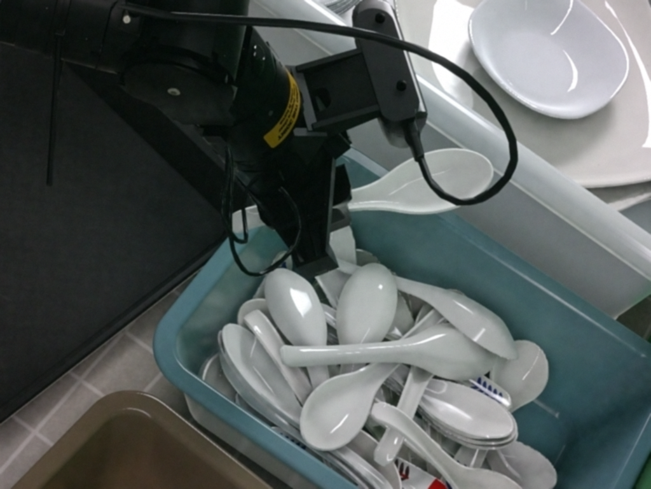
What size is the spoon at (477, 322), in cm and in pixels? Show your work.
Actual size ≈ 8.3 cm
Opposite edges: (415, 281), (517, 349)
Size in pixels = √((517 - 415)² + (349 - 281)²) = 123 px
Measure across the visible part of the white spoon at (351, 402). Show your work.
Actual size ≈ 3.8 cm
Opposite edges: (321, 383), (369, 413)
Size in pixels = √((369 - 321)² + (413 - 383)²) = 57 px
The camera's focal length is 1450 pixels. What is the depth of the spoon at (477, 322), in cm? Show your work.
Distance from the camera = focal length · actual size / size in pixels = 1450 · 8.3 / 123 = 97.8 cm
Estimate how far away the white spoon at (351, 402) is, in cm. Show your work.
Distance from the camera = focal length · actual size / size in pixels = 1450 · 3.8 / 57 = 96.7 cm
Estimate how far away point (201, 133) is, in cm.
74.4
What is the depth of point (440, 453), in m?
0.914
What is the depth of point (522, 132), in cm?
112.0
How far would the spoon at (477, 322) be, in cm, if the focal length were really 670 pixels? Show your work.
Distance from the camera = focal length · actual size / size in pixels = 670 · 8.3 / 123 = 45.2 cm
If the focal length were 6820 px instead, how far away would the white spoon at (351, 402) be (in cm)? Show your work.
Distance from the camera = focal length · actual size / size in pixels = 6820 · 3.8 / 57 = 454.7 cm
